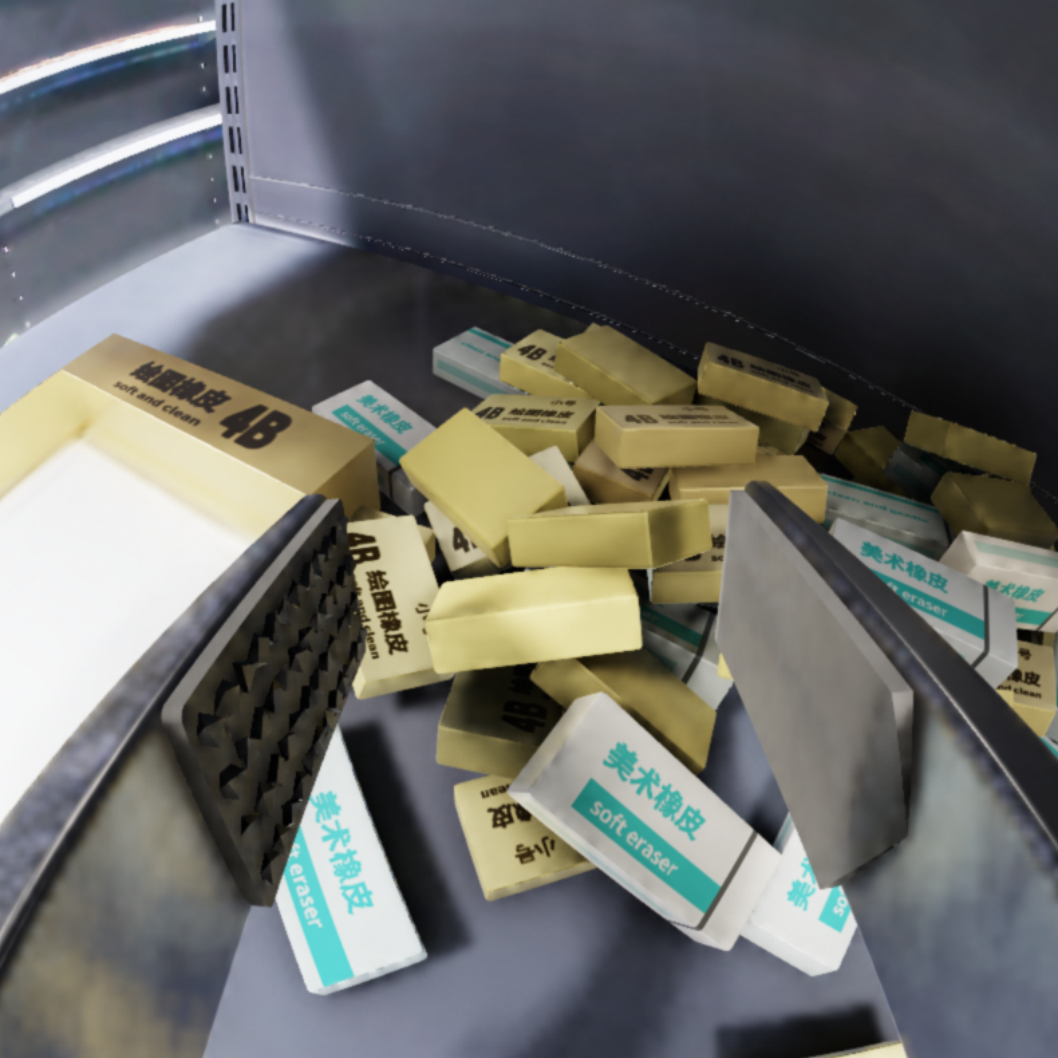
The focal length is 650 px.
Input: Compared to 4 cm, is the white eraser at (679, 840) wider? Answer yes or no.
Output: No.
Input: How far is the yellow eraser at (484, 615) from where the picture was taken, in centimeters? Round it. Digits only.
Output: 11
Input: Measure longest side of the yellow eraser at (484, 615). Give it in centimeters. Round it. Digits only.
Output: 4
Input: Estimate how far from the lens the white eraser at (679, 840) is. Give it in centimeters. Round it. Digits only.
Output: 11
